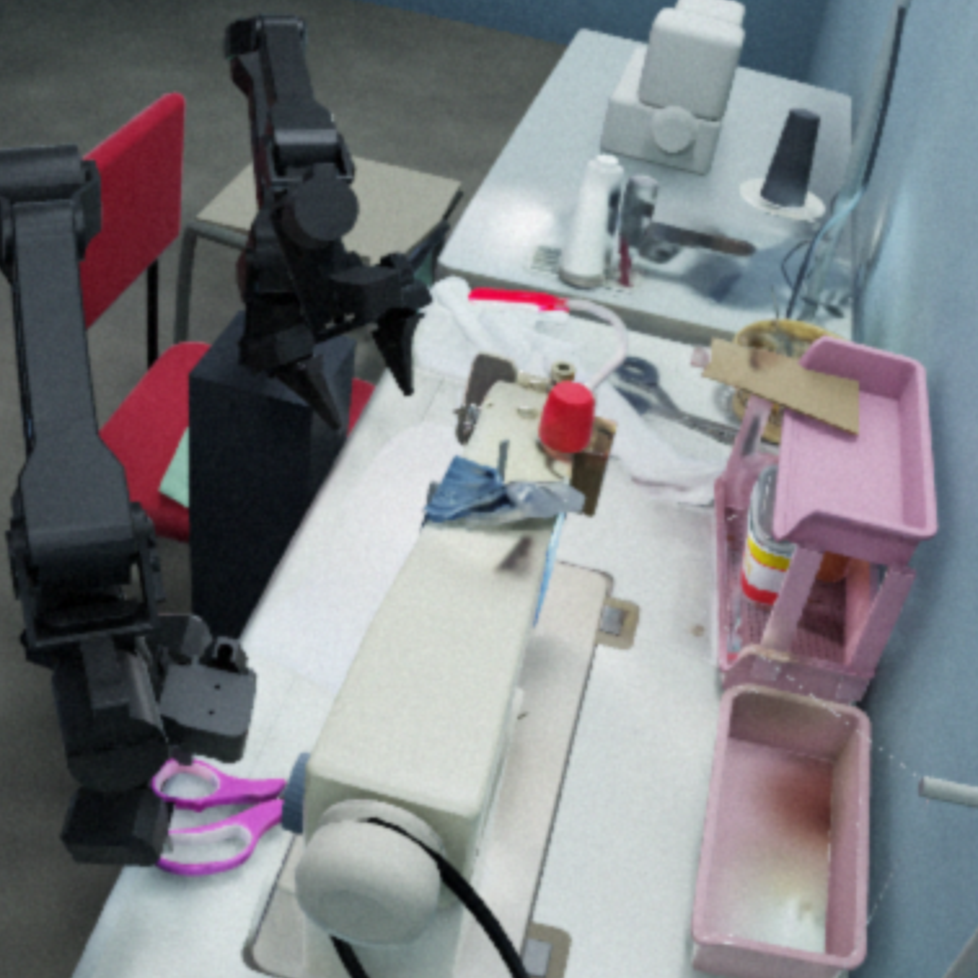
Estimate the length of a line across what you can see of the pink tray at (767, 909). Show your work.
Actual span ≈ 12.1 cm
Edges: (703, 828), (869, 850)
Span in the image = √((869 - 703)² + (850 - 828)²) = 167 px
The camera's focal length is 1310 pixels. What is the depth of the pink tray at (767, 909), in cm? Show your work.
Distance from the camera = focal length × actual span / span in the image = 1310 × 12.1 / 167 = 94.9 cm
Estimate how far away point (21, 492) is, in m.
0.64
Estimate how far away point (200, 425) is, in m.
1.31
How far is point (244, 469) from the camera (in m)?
1.34
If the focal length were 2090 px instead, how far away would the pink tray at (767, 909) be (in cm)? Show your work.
Distance from the camera = focal length × actual span / span in the image = 2090 × 12.1 / 167 = 151.4 cm
